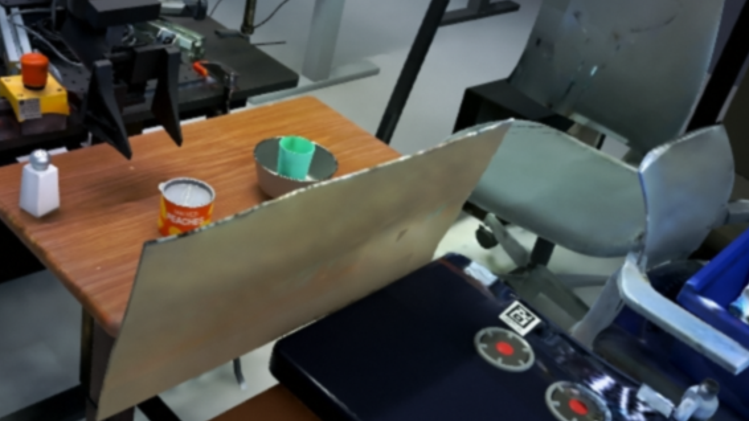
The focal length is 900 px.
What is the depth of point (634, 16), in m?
2.085
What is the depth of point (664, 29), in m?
2.031
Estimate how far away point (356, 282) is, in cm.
124.2
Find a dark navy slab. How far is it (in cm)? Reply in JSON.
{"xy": [424, 401], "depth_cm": 111.1}
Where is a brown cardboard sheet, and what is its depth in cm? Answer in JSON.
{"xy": [184, 283], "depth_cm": 91.2}
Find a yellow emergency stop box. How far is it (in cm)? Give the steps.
Pixel: (21, 98)
Edges: (10, 76), (66, 129)
Size in the image = sqrt((66 - 10)^2 + (129 - 76)^2) = 77 px
Real size ≈ 10.5 cm
Distance = focal length * real size / size in the image = 900 * 10.5 / 77 = 122.7 cm
